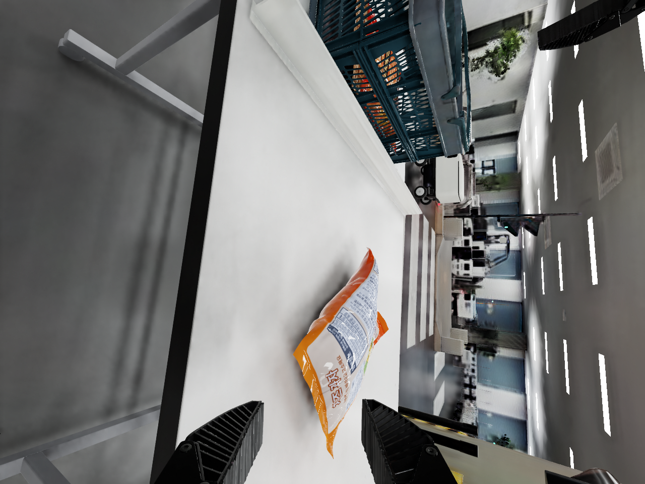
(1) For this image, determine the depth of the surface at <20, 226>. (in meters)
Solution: 0.642 meters.
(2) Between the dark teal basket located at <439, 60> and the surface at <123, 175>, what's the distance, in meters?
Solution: 0.901 meters
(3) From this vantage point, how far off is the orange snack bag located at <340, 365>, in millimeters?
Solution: Roughly 281 millimeters from the viewpoint.
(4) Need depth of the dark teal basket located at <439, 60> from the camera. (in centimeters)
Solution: About 30.1 centimeters from the camera.
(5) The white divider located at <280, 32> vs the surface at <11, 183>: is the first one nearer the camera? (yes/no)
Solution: yes
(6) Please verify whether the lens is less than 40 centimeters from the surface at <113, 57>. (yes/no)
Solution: no
